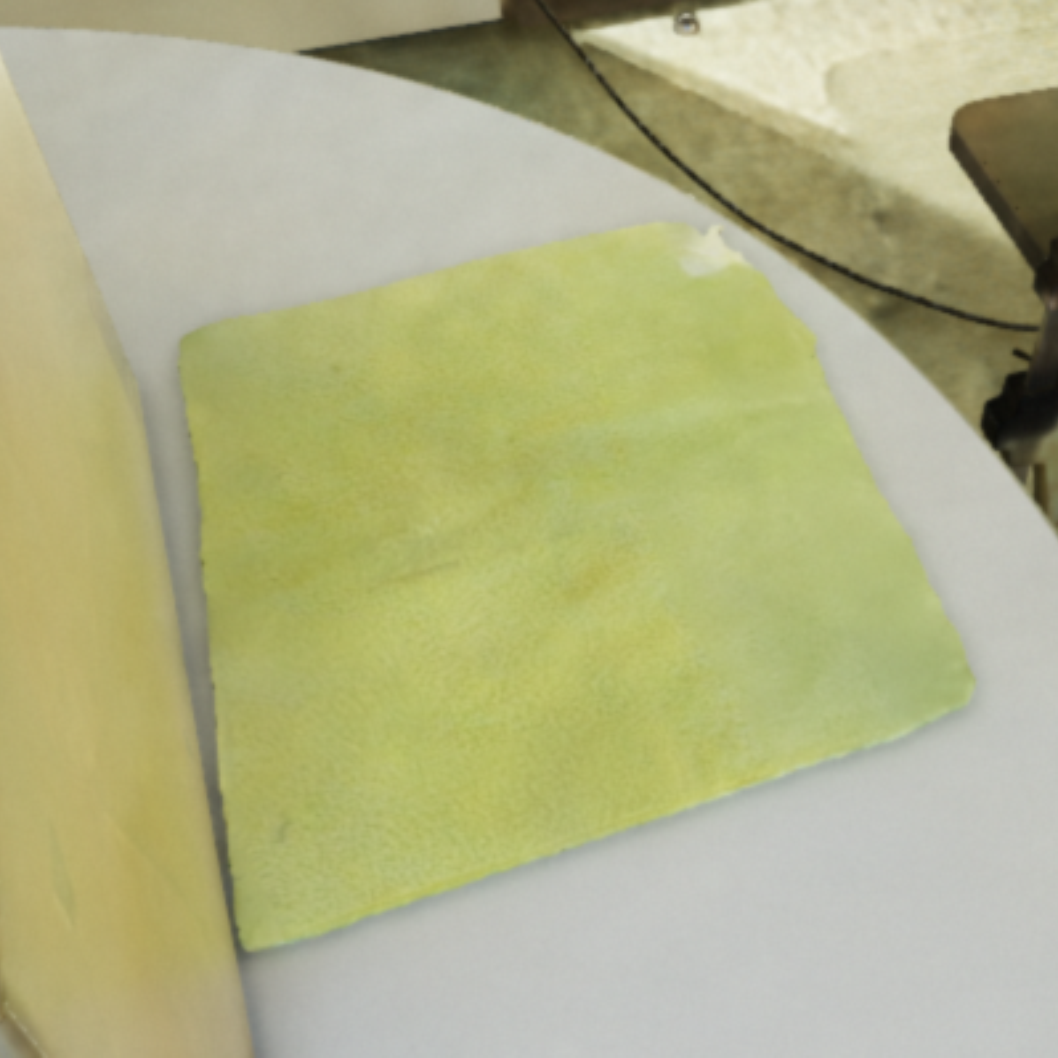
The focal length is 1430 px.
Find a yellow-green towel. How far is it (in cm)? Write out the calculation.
Location: (637, 478)
Opposite edges: (209, 648), (851, 429)
Apparent span = sqrt((851 - 209)**2 + (648 - 429)**2) = 678 px
Actual span ~ 32.0 cm
Distance = focal length * actual span / apparent span = 1430 * 32.0 / 678 = 67.5 cm
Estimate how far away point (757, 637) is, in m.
0.635
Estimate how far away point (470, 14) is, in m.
2.265
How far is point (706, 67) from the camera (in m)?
2.214
